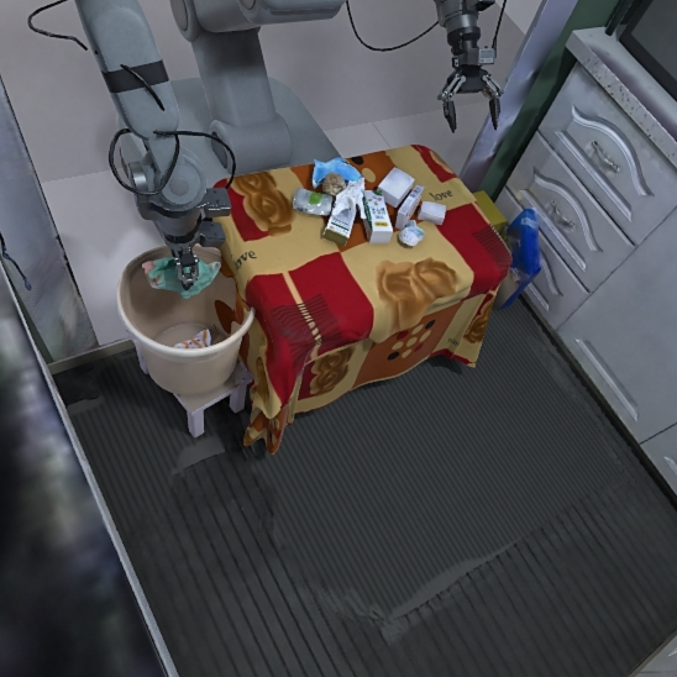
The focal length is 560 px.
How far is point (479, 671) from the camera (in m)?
1.395
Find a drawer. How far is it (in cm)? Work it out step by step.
Position in the image: (620, 185)
Opposite edges: (580, 177), (638, 126)
Size in the image = √((638 - 580)² + (177 - 126)²) = 77 px
Real size ≈ 21.3 cm
Depth = focal length × real size / size in the image = 560 × 21.3 / 77 = 154.9 cm
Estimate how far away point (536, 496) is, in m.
1.670
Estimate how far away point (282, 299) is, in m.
1.123
